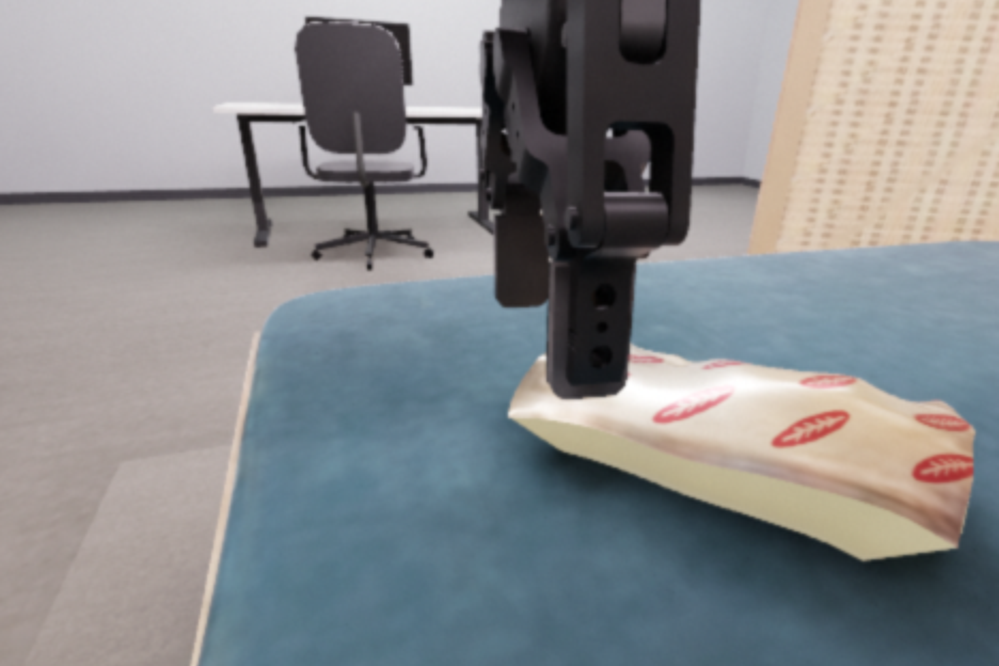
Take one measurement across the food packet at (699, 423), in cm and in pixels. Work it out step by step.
Physical span ~ 14.6 cm
Opposite edges: (525, 374), (968, 499)
Span in pixels = sqrt((968 - 525)**2 + (499 - 374)**2) = 460 px
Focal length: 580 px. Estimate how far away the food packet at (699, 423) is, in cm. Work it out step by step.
Depth = focal length * physical span / span in pixels = 580 * 14.6 / 460 = 18.4 cm
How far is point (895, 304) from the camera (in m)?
0.400
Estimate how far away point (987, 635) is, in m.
0.153
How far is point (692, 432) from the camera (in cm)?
19.1
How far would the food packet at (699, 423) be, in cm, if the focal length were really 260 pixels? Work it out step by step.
Depth = focal length * physical span / span in pixels = 260 * 14.6 / 460 = 8.3 cm
